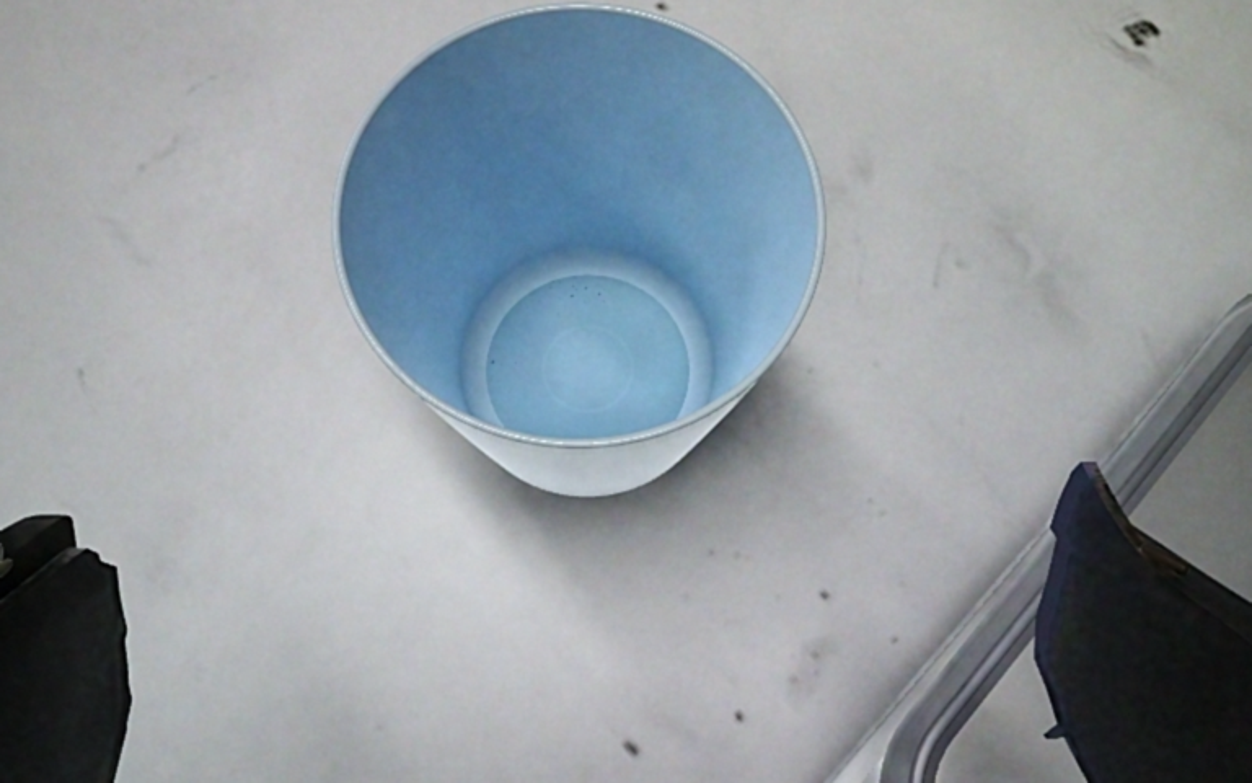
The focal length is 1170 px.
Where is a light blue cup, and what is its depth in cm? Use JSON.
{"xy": [615, 291], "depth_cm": 25.8}
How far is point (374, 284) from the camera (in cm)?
19.2
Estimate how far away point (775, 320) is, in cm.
19.6
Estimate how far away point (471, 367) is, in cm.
25.1
